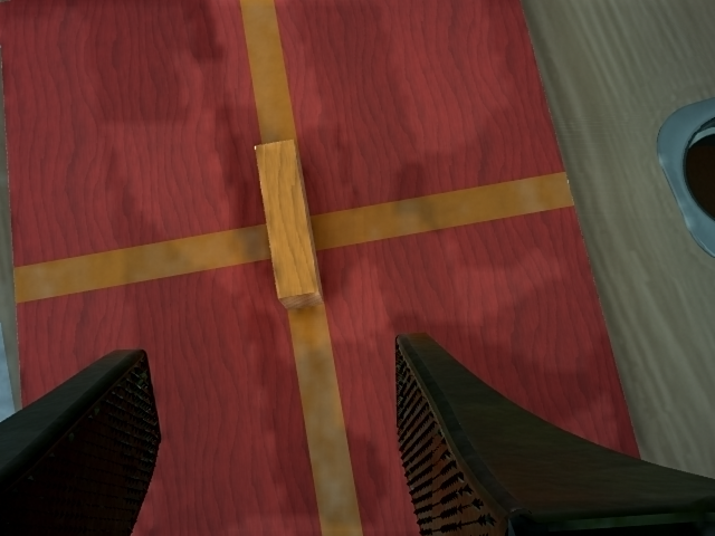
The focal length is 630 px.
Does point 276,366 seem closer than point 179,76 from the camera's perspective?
Yes

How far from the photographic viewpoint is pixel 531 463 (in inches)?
2.55

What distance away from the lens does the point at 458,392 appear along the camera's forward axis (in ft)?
0.29

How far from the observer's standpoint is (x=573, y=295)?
237mm

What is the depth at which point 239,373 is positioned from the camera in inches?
9.18

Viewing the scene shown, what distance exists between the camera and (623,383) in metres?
0.25

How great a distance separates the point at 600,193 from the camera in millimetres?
267

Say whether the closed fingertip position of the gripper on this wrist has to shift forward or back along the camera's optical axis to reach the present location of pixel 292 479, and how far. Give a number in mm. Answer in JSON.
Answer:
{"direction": "forward", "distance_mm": 104}

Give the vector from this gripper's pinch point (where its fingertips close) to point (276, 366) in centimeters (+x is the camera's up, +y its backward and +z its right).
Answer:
(-1.5, -11.3, -1.4)

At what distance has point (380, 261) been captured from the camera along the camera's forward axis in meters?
0.24

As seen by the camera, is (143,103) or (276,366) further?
(143,103)

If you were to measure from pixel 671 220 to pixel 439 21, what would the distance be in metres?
0.13

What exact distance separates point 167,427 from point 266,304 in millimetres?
57

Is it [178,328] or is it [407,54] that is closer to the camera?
[178,328]

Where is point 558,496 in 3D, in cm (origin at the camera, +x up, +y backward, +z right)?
(-2.0, -5.4, 1.7)

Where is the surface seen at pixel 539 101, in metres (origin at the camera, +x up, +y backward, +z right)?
(0.067, -0.254, 0.073)

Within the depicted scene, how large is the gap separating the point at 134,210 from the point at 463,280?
0.427ft

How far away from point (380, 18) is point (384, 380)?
14.8cm

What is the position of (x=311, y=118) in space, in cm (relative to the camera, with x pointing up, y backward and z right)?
(6.0, -25.4, -1.9)

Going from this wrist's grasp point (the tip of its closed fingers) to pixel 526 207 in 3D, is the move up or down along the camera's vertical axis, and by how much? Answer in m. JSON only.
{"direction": "up", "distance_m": 0.045}

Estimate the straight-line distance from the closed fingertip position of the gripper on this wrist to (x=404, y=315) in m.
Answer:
0.12

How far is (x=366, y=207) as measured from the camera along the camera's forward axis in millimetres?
246

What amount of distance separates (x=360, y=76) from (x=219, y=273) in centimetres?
9.8

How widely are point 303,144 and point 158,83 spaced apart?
66 millimetres

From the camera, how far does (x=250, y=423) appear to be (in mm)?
229
